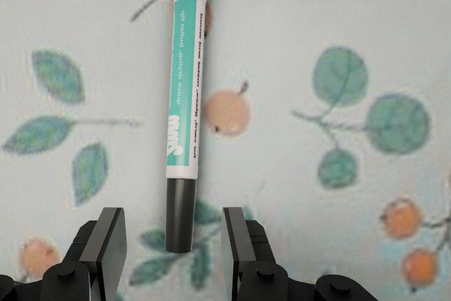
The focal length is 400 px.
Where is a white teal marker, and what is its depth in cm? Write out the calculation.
Position in the image: (187, 166)
Opposite edges: (169, 88), (201, 89)
Apparent span = √((201 − 169)² + (89 − 88)²) = 32 px
Actual span ≈ 1.6 cm
Distance from the camera = focal length × actual span / apparent span = 400 × 1.6 / 32 = 20.0 cm
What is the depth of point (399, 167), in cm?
21.5
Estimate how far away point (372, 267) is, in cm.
21.7
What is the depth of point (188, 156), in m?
0.199
